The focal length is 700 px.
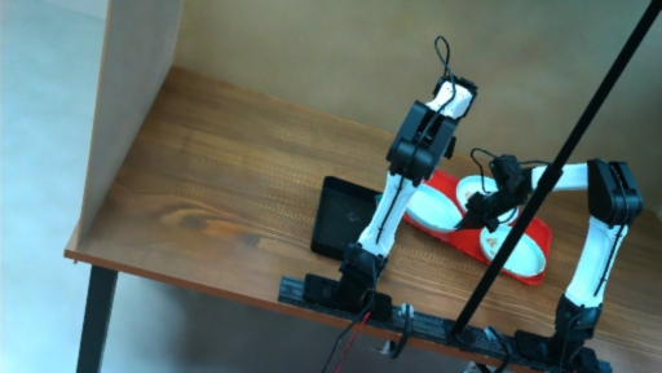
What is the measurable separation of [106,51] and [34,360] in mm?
1224

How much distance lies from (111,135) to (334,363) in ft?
4.090

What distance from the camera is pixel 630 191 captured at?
1.441 m

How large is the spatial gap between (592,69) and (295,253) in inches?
40.90

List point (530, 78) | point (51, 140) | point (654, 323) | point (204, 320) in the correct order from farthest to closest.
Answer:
point (51, 140) > point (204, 320) > point (530, 78) > point (654, 323)

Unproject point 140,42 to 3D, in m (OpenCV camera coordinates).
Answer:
(-0.397, -0.300, 1.456)

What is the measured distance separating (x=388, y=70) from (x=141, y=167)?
0.775 meters

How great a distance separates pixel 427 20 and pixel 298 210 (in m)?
0.658

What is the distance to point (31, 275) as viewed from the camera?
2.252 m

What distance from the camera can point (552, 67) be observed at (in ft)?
6.582

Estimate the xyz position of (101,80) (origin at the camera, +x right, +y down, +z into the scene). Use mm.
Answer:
(-393, -181, 1198)

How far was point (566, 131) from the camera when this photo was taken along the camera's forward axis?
2129 mm

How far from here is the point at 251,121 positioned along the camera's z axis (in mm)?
1972

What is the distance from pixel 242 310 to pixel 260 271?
0.918 m

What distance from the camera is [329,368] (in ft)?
7.659

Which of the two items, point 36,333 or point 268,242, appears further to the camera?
point 36,333

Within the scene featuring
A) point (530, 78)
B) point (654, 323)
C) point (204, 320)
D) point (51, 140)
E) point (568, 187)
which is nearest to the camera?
point (568, 187)

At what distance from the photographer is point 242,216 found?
1.655 m

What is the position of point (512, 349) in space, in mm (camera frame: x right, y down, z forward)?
(406, 363, 1565)

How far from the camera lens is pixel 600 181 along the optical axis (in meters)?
1.420

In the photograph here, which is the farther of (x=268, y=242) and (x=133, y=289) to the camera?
(x=133, y=289)

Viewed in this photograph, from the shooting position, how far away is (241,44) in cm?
201.2

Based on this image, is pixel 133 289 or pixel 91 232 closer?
pixel 91 232
